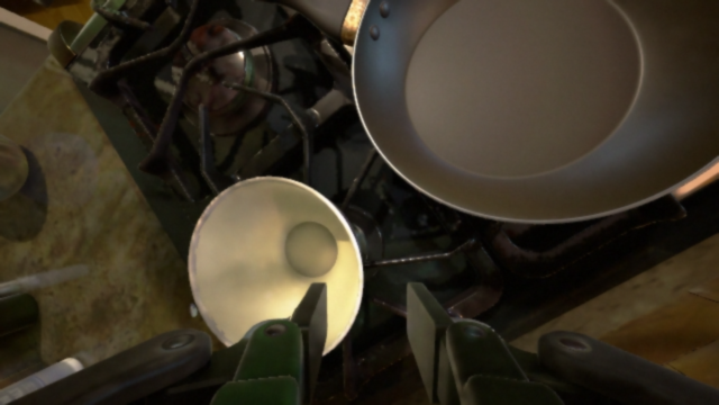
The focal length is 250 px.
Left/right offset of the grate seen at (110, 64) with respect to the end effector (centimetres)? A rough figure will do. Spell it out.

left: twenty-nine centimetres

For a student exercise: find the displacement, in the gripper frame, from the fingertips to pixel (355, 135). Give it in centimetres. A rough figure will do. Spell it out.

left: one centimetre, then up: eleven centimetres, then forward: sixteen centimetres

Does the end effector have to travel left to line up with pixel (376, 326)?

no

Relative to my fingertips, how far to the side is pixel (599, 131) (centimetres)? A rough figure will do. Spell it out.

right: fourteen centimetres

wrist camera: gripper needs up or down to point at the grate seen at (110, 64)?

up

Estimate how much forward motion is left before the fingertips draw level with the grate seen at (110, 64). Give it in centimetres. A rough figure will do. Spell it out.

eighteen centimetres

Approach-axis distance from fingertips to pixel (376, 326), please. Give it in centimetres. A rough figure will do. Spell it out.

sixteen centimetres

